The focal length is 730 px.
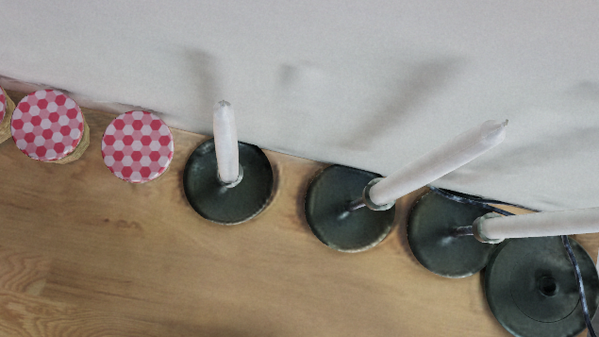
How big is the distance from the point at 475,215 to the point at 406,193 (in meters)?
0.341

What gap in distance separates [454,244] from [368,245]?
0.360 feet

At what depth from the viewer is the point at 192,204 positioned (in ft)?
3.085

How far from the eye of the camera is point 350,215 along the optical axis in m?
0.955

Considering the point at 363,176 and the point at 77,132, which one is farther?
the point at 363,176

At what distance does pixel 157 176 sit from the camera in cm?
86.2

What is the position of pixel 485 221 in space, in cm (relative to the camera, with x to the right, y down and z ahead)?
(20.3, 5.8, 82.7)

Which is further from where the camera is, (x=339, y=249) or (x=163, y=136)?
(x=339, y=249)

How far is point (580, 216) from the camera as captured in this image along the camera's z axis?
24.24 inches

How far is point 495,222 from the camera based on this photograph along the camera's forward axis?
31.21 inches

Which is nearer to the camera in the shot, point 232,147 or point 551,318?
point 232,147

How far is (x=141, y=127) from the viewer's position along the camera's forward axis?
2.819ft

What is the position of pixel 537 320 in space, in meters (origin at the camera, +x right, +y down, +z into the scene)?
(0.295, 0.189, 0.949)

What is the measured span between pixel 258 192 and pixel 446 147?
47.2cm

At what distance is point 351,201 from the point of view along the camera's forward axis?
37.44 inches

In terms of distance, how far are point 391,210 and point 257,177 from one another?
7.02 inches

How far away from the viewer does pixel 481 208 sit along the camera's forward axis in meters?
0.974
